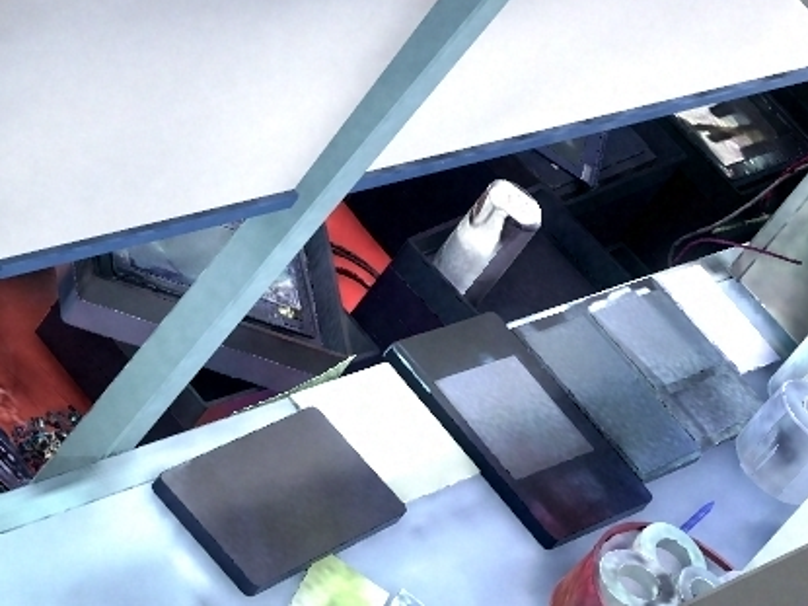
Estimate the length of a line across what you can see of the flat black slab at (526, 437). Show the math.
Real span ≈ 25.6 cm
Endpoints: (435, 329), (603, 527)
Apparent span = √((603 − 435)² + (527 − 329)²) = 260 px
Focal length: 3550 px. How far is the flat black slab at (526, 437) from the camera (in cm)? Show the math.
Distance from the camera = focal length × real span / apparent span = 3550 × 25.6 / 260 = 349.5 cm
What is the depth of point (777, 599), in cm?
204.3
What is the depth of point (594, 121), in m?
3.26
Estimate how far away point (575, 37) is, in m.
3.07
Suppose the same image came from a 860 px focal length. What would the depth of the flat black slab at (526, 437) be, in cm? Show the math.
Distance from the camera = focal length × real span / apparent span = 860 × 25.6 / 260 = 84.7 cm
